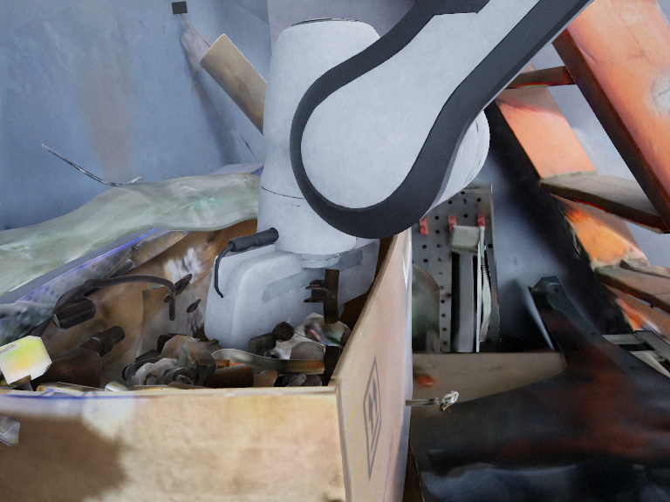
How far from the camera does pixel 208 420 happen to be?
0.225m

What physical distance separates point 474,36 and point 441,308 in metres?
1.116

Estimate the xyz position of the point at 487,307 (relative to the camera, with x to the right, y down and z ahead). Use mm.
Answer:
(257, 95, 830)

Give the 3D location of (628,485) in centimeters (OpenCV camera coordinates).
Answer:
(22.3, 17.8, 37.3)

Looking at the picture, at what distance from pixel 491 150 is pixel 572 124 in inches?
9.47

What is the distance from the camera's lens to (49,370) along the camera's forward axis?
300mm

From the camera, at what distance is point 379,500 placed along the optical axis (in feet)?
1.027

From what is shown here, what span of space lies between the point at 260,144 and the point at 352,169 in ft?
3.209

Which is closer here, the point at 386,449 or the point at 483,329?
the point at 386,449

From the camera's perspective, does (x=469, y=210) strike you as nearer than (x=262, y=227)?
No

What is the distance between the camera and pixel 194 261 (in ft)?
1.933

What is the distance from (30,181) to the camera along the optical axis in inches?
18.02

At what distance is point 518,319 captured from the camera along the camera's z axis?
1.562 meters

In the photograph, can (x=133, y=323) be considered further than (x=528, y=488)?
Yes

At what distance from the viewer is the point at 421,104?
247 millimetres

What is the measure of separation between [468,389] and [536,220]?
0.963 meters

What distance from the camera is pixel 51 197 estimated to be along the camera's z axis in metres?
0.483
